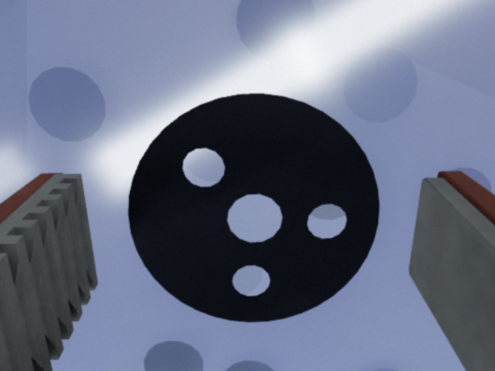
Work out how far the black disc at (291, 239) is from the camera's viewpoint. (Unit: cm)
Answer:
8.8 centimetres
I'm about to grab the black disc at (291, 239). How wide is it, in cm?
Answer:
4.6 centimetres
